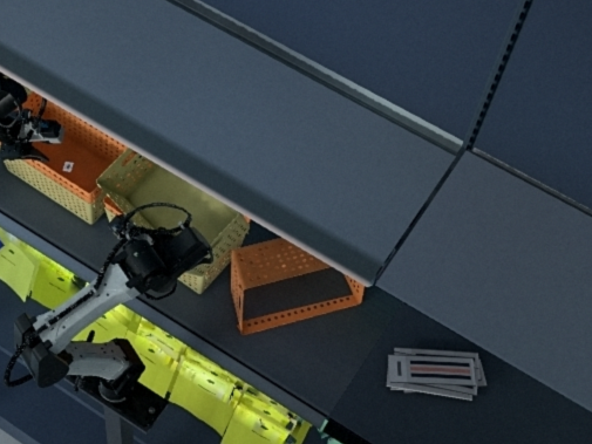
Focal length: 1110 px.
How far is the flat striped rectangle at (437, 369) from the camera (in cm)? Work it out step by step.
Real size ≈ 18.0 cm
Endpoints: (389, 368), (474, 371)
Size in pixels = √((474 - 389)² + (371 - 368)²) = 85 px
Distance from the camera = focal length · real size / size in pixels = 1110 · 18.0 / 85 = 235.1 cm
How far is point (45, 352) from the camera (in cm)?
187.1
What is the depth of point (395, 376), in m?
2.310
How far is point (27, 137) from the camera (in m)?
2.172
